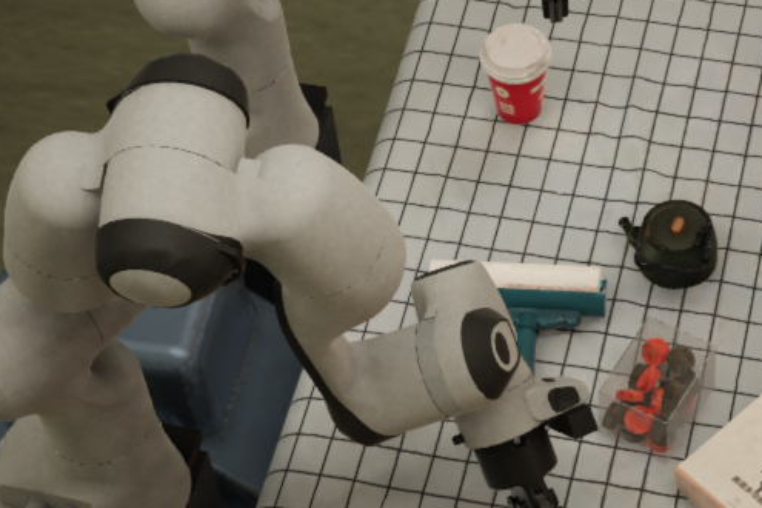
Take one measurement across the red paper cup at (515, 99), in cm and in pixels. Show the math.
True span ≈ 5.8 cm
Edges: (494, 101), (543, 97)
Apparent span = √((543 - 494)² + (101 - 97)²) = 49 px
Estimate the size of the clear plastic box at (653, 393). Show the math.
True span ≈ 13.9 cm
Edges: (622, 444), (691, 334)
Apparent span = √((691 - 622)² + (444 - 334)²) = 130 px
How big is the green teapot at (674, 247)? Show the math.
True span ≈ 10.0 cm
Edges: (658, 204), (690, 287)
Apparent span = √((690 - 658)² + (287 - 204)²) = 89 px
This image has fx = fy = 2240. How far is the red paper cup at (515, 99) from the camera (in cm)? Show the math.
Depth = focal length · true span / apparent span = 2240 · 5.8 / 49 = 265.1 cm
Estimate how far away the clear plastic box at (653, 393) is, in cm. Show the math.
Depth = focal length · true span / apparent span = 2240 · 13.9 / 130 = 239.5 cm
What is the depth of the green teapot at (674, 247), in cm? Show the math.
Depth = focal length · true span / apparent span = 2240 · 10.0 / 89 = 251.7 cm
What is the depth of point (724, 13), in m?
2.766
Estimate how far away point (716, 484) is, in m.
2.307
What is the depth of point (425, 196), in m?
2.621
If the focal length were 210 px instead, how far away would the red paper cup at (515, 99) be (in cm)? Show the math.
Depth = focal length · true span / apparent span = 210 · 5.8 / 49 = 24.9 cm
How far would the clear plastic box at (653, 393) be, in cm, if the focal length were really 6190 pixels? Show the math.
Depth = focal length · true span / apparent span = 6190 · 13.9 / 130 = 661.9 cm
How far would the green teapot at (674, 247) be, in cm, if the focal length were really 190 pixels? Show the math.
Depth = focal length · true span / apparent span = 190 · 10.0 / 89 = 21.3 cm
